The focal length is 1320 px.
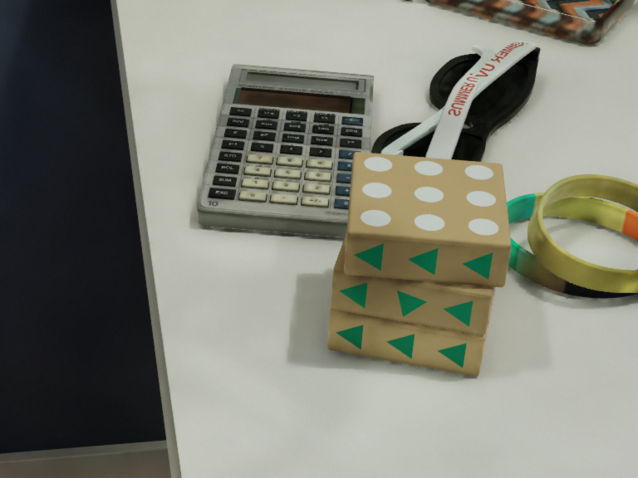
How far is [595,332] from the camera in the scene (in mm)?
502

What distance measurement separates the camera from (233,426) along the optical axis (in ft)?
1.462

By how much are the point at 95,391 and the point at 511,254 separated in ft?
2.865

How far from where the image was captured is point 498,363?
1.585 ft

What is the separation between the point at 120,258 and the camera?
1.253m

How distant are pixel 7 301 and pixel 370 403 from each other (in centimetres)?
85.7

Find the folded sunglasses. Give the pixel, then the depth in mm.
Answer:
[462, 91], 600 mm

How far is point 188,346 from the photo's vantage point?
0.481m

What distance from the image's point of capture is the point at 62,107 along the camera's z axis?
3.788 ft

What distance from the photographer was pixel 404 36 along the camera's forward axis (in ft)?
2.352

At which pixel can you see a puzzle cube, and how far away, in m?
[409,238], 0.448 m

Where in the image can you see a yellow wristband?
(536, 231)

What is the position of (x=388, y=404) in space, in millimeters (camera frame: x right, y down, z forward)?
(24, 58, 460)

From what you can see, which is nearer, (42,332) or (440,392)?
(440,392)

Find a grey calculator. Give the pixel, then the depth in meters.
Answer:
(287, 130), 0.600 meters

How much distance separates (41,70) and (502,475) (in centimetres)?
79.1

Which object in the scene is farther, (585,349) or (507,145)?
(507,145)

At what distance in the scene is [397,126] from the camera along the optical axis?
0.619 metres

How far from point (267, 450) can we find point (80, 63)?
755 millimetres

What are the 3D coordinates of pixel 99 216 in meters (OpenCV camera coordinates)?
(-0.204, -0.021, 1.223)

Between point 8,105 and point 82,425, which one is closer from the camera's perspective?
point 8,105
